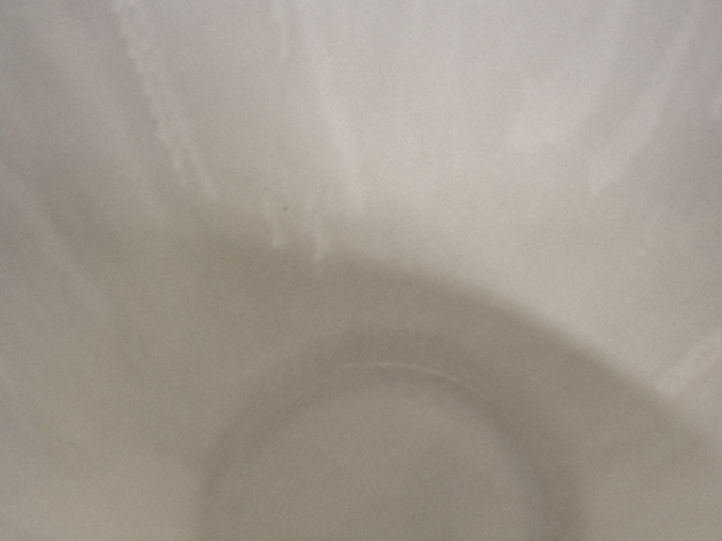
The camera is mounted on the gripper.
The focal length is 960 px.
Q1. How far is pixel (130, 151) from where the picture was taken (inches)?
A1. Looks like 4.1 in.

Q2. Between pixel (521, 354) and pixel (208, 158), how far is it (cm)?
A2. It comes to 6.2 cm.

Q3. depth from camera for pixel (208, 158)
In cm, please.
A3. Approximately 11.5 cm.

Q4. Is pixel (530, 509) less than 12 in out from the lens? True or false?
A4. True

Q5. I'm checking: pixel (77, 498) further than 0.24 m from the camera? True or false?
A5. False

